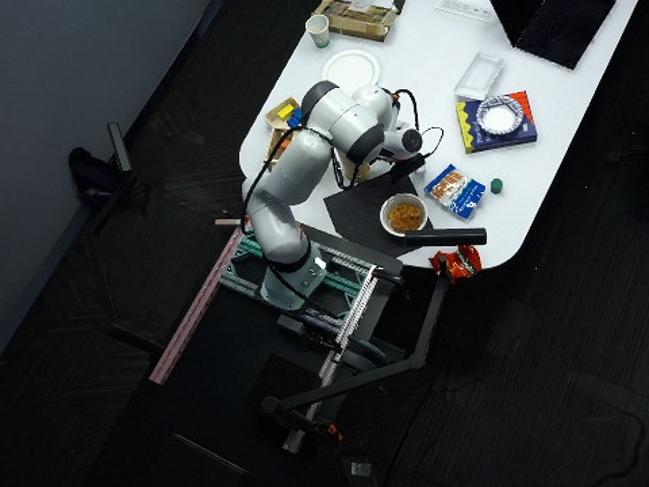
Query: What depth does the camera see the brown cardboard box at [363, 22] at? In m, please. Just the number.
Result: 2.30
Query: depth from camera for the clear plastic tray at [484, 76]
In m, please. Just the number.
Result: 2.17
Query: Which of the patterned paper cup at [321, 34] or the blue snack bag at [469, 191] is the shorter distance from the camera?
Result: blue snack bag
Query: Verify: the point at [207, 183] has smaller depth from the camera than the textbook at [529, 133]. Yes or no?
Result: no
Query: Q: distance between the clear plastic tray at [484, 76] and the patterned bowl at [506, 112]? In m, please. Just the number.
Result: 0.19
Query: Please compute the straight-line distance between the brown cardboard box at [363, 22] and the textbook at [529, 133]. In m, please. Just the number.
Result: 0.76
